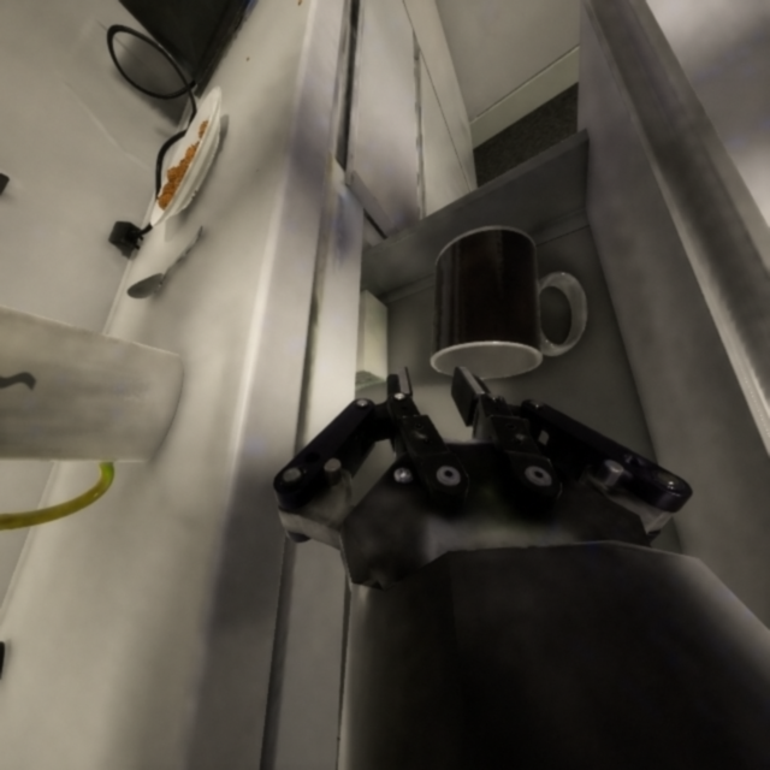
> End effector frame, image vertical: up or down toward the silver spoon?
up
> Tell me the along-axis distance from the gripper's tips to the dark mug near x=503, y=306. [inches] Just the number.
1.3
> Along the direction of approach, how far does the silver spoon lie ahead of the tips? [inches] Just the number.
7.0
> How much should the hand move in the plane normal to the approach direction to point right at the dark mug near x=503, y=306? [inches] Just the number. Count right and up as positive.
(2.2, 1.7)
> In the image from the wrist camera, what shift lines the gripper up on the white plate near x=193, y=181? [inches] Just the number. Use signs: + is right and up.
(-9.9, 5.9)
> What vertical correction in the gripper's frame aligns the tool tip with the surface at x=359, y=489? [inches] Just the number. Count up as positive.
-7.1
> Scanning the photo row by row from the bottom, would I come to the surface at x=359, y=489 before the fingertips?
yes
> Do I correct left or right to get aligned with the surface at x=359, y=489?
left
